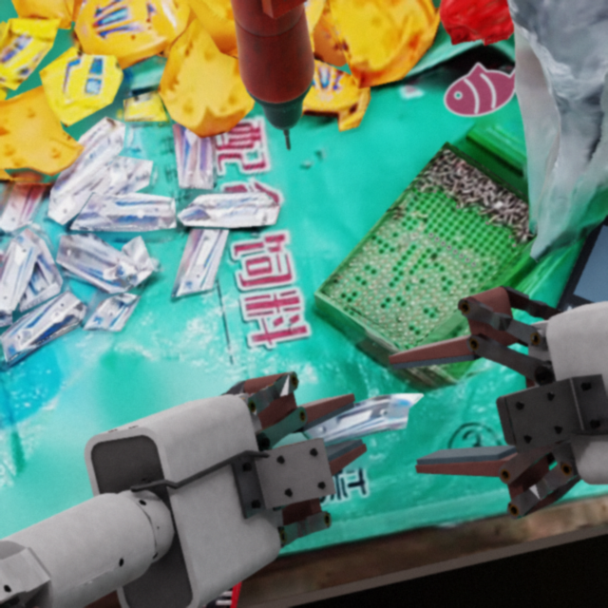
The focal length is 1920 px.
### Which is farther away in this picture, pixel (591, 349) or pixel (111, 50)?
Pixel (111, 50)

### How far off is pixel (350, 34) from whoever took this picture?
121.5 cm

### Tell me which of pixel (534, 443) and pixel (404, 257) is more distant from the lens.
Pixel (404, 257)

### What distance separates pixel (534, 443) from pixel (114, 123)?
44.5 cm

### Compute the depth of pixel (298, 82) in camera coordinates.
102.2 cm

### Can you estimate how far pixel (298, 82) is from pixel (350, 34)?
20.3 cm

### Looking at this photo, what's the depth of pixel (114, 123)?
122.6 cm

